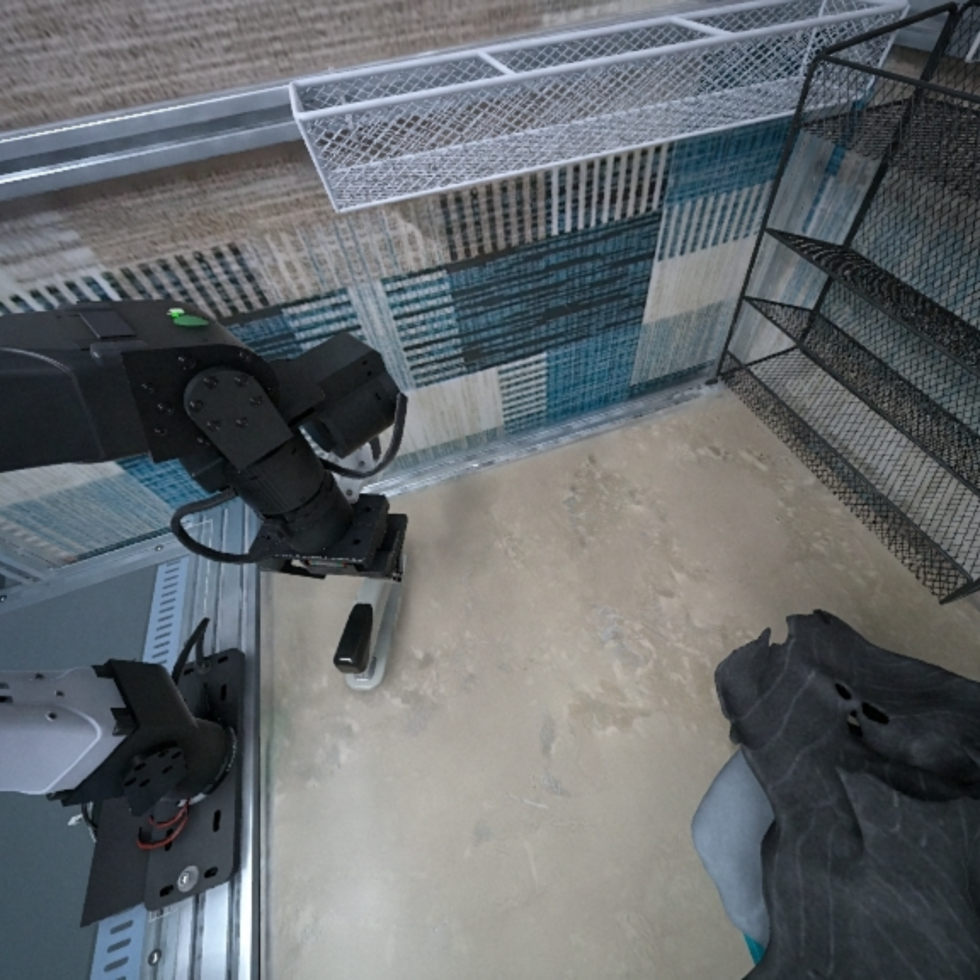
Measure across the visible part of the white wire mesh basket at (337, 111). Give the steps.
Physical size: about 8.9 cm
Edges: (594, 28), (620, 151)
Apparent size = sqrt((620 - 594)^2 + (151 - 28)^2) = 126 px
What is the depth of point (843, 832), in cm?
22.6
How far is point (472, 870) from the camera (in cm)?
35.4
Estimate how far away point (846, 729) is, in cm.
26.3
